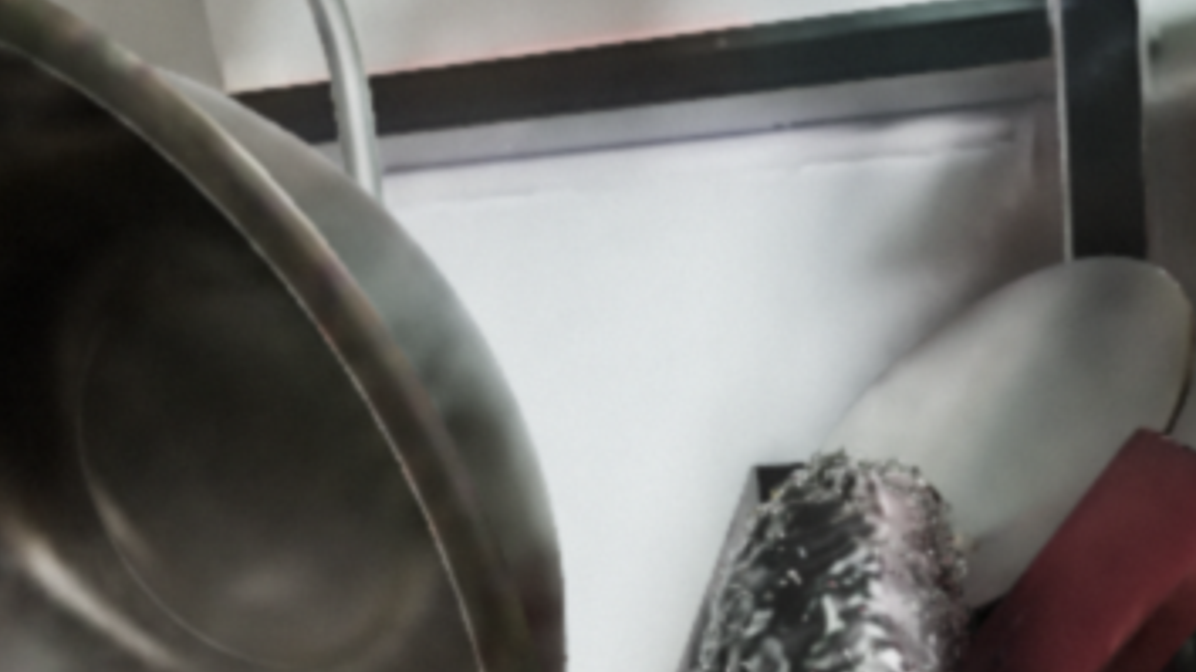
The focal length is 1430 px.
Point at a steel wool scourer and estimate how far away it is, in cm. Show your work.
Position in the image: (805, 653)
Opposite edges: (713, 606), (962, 606)
Apparent size = 962 - 713 = 249 px
Physical size ≈ 4.9 cm
Distance from the camera = focal length * physical size / apparent size = 1430 * 4.9 / 249 = 28.1 cm
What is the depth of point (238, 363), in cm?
19.3
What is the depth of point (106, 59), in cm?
12.0
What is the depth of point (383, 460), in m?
0.186
